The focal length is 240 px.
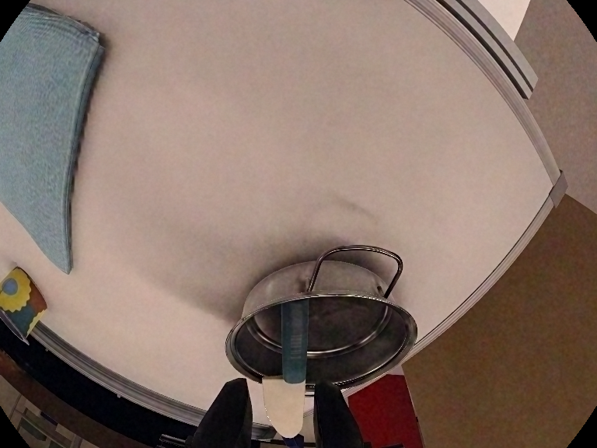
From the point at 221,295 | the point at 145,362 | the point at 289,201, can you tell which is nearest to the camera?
the point at 289,201

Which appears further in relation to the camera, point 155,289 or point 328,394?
point 155,289

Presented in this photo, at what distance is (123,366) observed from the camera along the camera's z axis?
198mm

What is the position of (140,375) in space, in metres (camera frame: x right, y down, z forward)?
(-0.190, 0.181, 0.204)

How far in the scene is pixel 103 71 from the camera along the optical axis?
6.7cm

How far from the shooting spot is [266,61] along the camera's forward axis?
7.3cm

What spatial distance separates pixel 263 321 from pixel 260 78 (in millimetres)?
126

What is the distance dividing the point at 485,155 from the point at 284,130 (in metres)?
0.095

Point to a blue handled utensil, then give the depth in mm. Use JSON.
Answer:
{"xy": [288, 386], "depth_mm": 122}

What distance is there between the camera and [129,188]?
95 mm

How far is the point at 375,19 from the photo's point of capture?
6.3 centimetres

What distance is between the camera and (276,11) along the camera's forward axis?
6.3 centimetres

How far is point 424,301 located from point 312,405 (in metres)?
0.190

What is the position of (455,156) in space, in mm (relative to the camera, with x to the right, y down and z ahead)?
(70, -30, 89)

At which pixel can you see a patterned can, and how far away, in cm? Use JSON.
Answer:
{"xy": [36, 297], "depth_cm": 13.6}

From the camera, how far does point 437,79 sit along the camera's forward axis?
73 mm

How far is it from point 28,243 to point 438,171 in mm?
301

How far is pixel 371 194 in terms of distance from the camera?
0.098 meters

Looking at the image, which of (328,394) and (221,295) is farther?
(221,295)
